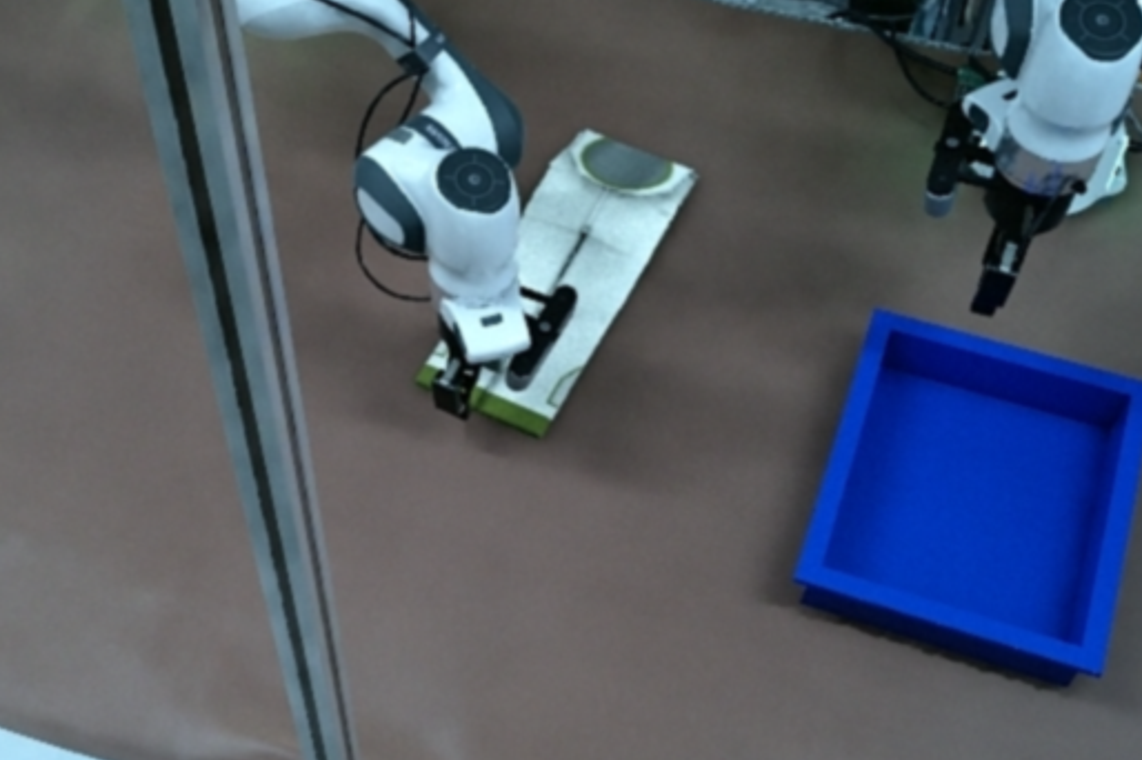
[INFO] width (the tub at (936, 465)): 1.0 feet
